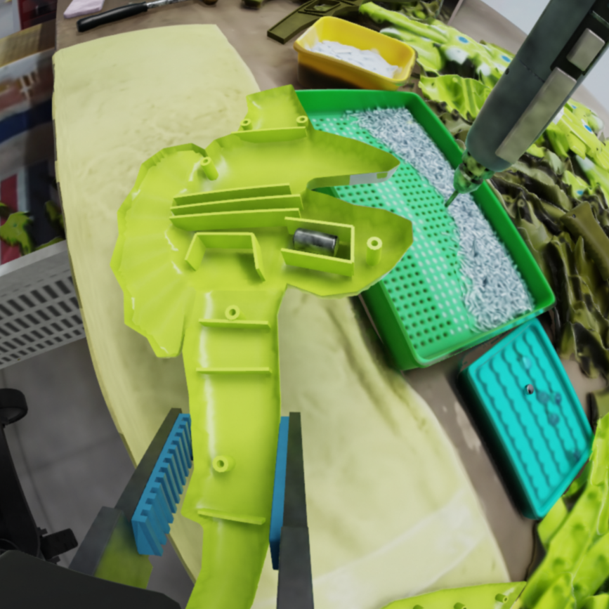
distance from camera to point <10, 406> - 61.9 centimetres
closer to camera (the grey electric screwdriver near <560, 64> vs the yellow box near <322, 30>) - the grey electric screwdriver
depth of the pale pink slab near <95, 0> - 36.5 centimetres
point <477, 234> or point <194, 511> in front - point <194, 511>
